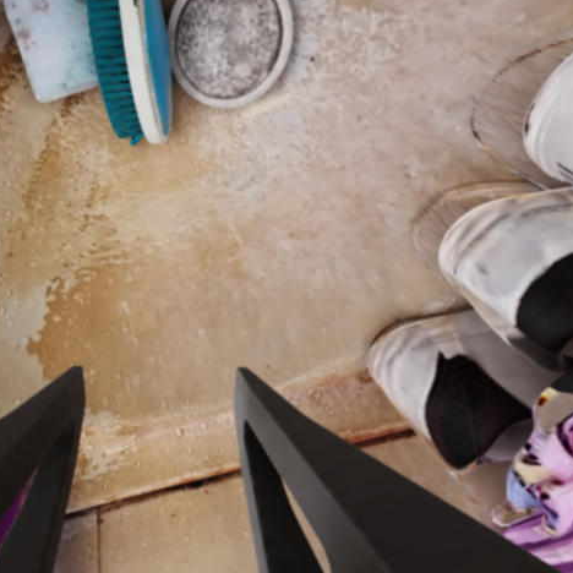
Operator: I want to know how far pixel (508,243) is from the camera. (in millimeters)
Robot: about 213 millimeters
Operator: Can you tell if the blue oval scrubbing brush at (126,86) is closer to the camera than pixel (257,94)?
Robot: yes
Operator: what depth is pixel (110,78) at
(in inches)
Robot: about 9.7 inches
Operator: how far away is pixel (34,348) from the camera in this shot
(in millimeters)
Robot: about 251 millimeters
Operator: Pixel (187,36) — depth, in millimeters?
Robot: about 279 millimeters
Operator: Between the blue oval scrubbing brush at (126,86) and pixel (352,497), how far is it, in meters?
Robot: about 0.292 meters
